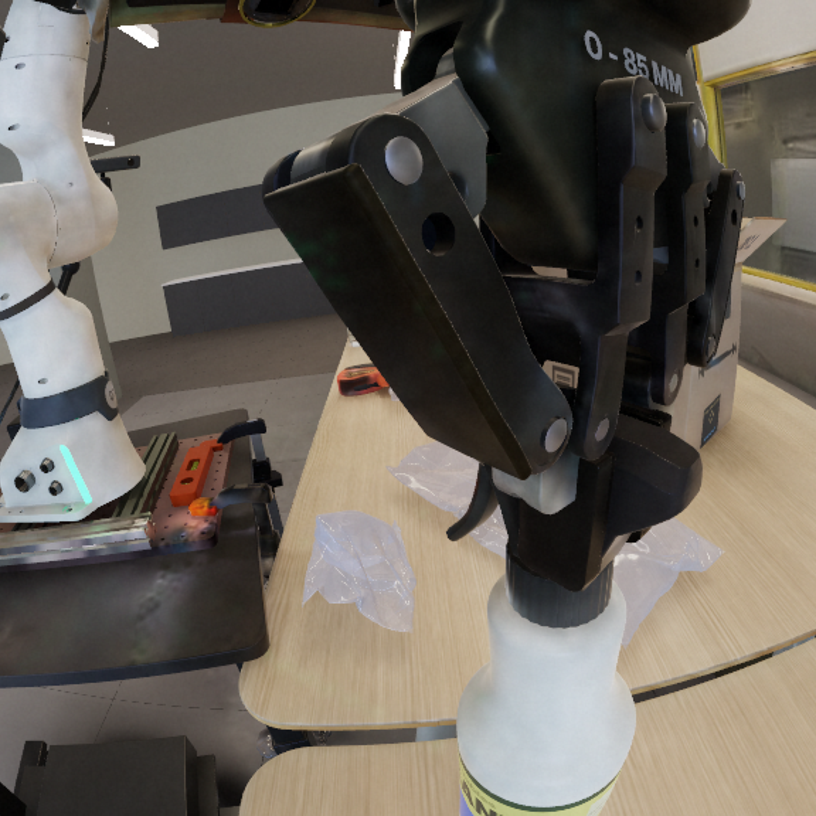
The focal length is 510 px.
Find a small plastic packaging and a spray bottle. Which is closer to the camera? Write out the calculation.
Small plastic packaging: at (369, 565), depth: about 42.0 cm
Spray bottle: at (556, 724), depth: about 12.8 cm
Comparison: 12.8 < 42.0
Closer to the camera: spray bottle
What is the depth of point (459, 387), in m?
0.066
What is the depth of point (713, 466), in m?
0.592
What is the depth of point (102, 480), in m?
0.527
